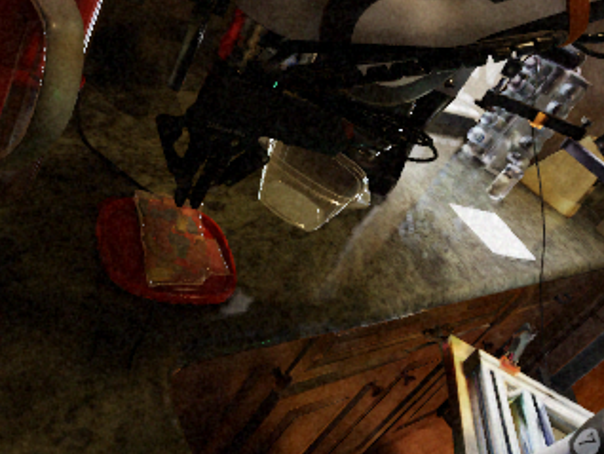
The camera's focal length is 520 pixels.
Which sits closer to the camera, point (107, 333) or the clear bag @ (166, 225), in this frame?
point (107, 333)
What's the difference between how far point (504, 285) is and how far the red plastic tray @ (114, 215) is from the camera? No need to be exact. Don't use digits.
forty-three centimetres
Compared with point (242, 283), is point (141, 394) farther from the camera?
no
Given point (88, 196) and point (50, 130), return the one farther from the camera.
point (88, 196)
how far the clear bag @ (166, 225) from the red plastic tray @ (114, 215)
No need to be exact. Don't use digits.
six centimetres
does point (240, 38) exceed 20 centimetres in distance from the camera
yes
